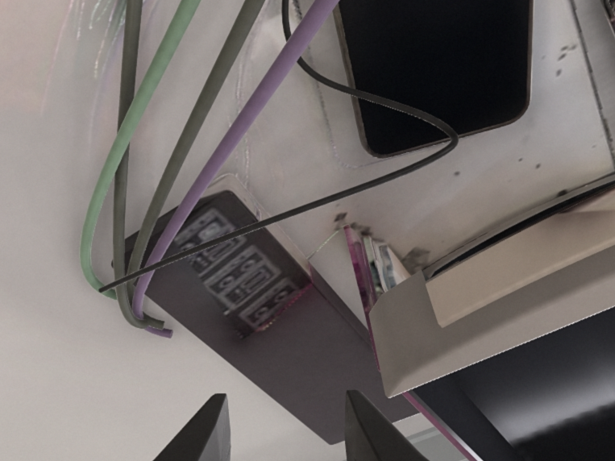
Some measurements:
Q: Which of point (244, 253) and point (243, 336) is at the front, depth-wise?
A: point (244, 253)
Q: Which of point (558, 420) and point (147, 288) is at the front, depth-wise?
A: point (558, 420)
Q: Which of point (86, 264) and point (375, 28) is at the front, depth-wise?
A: point (375, 28)
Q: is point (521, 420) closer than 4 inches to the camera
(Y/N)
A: N
